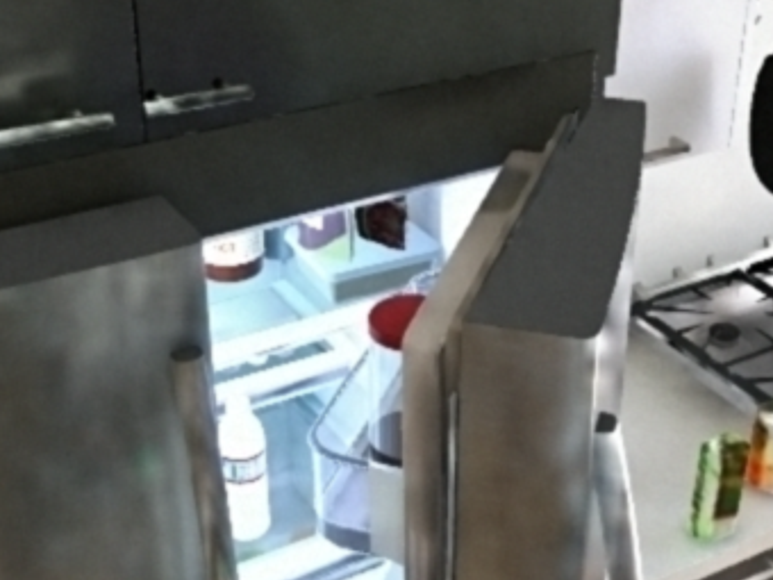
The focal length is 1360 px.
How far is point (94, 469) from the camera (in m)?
1.089
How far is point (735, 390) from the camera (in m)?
2.488
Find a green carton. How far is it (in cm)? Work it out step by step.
Location: (724, 465)
Edge pixels: (706, 545), (728, 432)
Apparent size = √((728 - 706)² + (545 - 432)²) = 115 px
True size ≈ 18.4 cm
Distance from the camera = focal length × true size / apparent size = 1360 × 18.4 / 115 = 217.6 cm
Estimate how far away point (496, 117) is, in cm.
130.0
